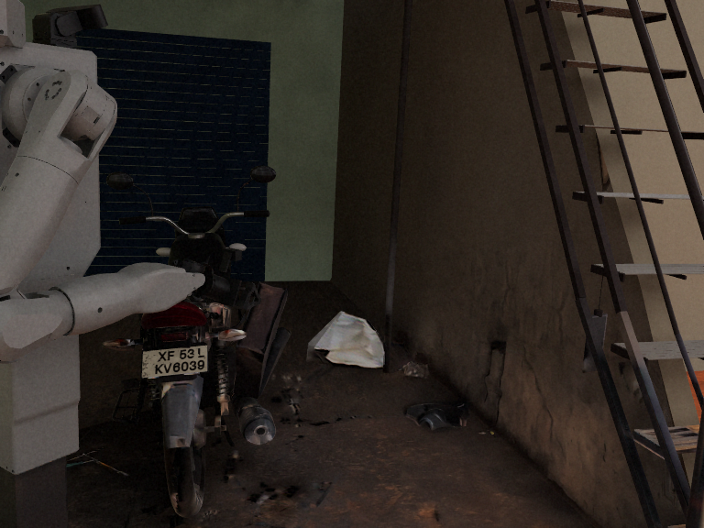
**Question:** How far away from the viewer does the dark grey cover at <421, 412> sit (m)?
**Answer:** It's about 3.49 m away.

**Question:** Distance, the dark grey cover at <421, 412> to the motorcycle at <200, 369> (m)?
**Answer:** Straight line: 1.59 m.

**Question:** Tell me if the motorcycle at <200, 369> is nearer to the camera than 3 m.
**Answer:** yep

